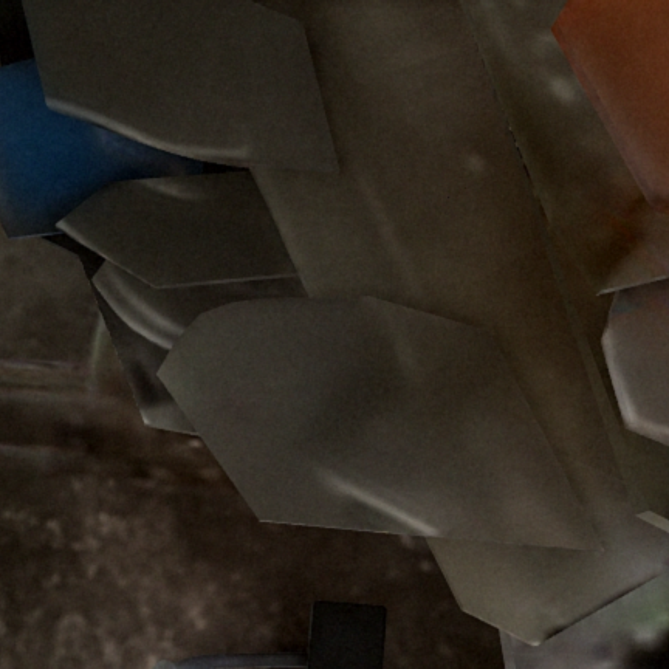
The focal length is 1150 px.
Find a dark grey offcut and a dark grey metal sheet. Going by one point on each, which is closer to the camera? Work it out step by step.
Dark grey offcut: pixel (431, 421), depth ≈ 31.9 cm
Dark grey metal sheet: pixel (237, 226), depth ≈ 35.7 cm
Comparison: 31.9 < 35.7
Closer: dark grey offcut
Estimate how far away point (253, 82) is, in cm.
33.5
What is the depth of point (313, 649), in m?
0.470
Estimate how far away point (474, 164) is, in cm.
33.7
